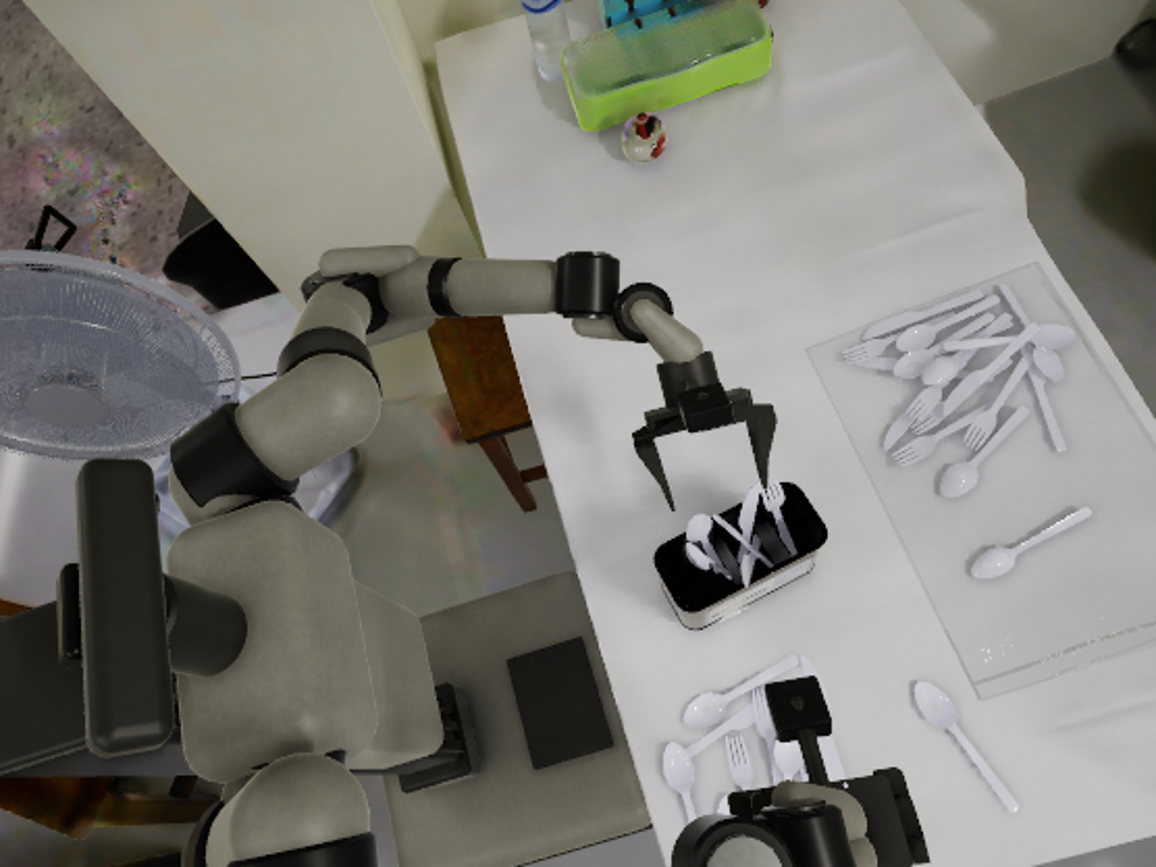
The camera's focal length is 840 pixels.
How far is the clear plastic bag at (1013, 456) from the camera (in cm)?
95.5
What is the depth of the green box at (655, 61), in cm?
121.2
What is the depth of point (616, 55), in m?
1.253
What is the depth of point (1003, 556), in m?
0.945
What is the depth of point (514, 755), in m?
1.495
